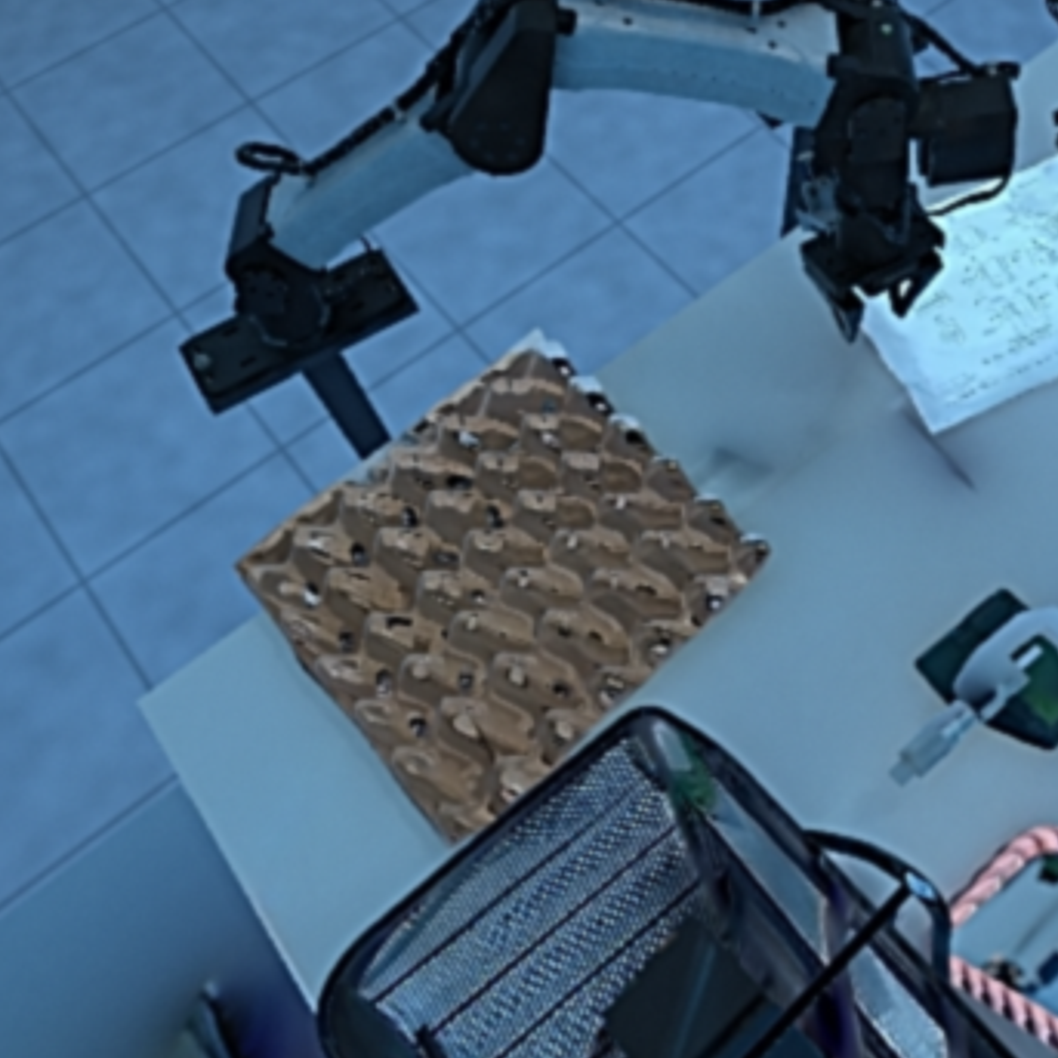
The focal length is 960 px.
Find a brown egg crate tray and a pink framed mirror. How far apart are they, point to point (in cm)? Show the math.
Brown egg crate tray: pixel (615, 562), depth ≈ 80.1 cm
Pink framed mirror: pixel (1047, 926), depth ≈ 62.6 cm
Offset across the image ≈ 37.2 cm
Depth offset = 80.1 − 62.6 = 17.5 cm
Distance = √(offset across the image² + depth offset²) = √(37.2² + 17.5²) = 41.1 cm
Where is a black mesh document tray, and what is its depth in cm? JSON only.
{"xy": [491, 982], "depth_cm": 53.3}
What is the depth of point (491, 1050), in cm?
52.0
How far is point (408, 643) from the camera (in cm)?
75.7
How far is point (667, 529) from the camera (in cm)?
81.3
